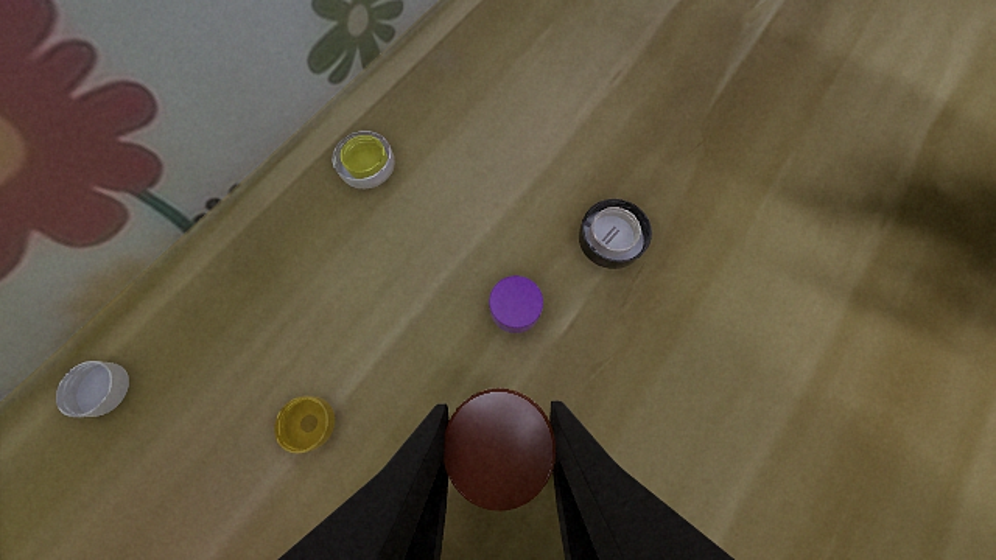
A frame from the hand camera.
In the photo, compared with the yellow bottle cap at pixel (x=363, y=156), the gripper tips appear lower.
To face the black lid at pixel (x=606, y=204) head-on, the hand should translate 0.071 m right and 0.020 m up.
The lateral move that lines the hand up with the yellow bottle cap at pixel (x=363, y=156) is 0.094 m left.
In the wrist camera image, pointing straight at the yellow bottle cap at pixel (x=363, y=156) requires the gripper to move up.
